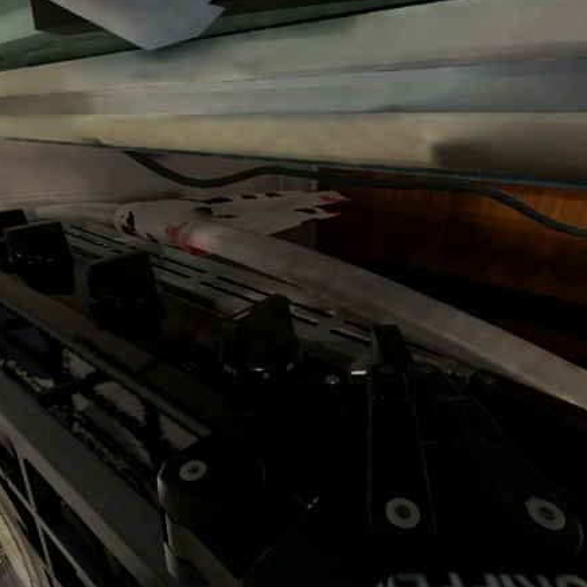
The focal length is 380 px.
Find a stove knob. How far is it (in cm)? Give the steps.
Location: (128, 275)
Endpoints: (113, 254), (128, 313)
Apparent size = √((128 - 113)² + (313 - 254)²) = 61 px
Actual size ≈ 4.9 cm
Depth = focal length × actual size / apparent size = 380 × 4.9 / 61 = 30.5 cm
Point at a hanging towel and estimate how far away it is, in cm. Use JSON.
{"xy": [230, 210], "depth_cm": 38.0}
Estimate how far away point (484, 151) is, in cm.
8.9
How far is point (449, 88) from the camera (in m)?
0.10
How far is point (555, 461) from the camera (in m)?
0.10
